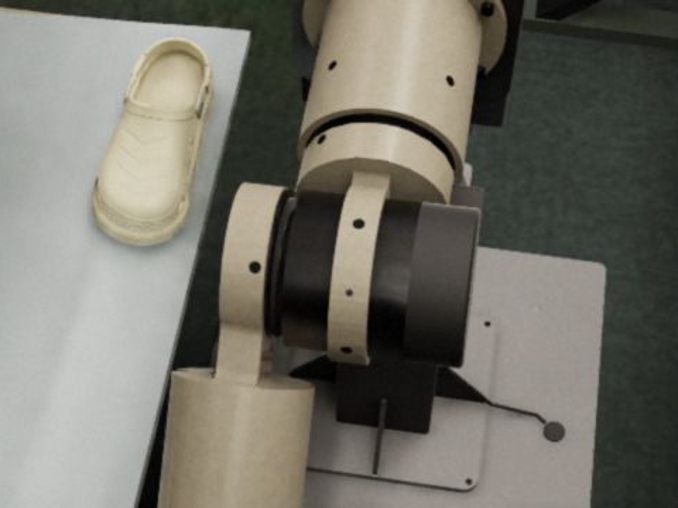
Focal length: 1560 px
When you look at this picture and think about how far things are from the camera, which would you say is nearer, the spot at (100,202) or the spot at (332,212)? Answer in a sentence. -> Looking at the spot at (100,202) and the spot at (332,212), the camera sits closer to the spot at (332,212).
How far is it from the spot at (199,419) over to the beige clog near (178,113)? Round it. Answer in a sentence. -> Taking depth into account, the spot at (199,419) and the beige clog near (178,113) are 76cm apart.
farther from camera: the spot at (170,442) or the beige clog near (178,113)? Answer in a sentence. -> From the camera's viewpoint, the farther of the spot at (170,442) and the beige clog near (178,113) is the beige clog near (178,113).
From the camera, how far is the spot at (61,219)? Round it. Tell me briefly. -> Measured from the camera, the spot at (61,219) is 176cm away.
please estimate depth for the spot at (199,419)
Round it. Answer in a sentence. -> The z-distance from the camera to the spot at (199,419) is 102cm.
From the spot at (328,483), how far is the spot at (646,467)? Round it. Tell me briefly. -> The spot at (328,483) and the spot at (646,467) are 59cm apart.
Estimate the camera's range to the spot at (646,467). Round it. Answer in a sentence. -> The image puts the spot at (646,467) at a depth of 230cm.
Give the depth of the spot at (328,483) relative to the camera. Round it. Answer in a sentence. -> The z-distance from the camera to the spot at (328,483) is 195cm.
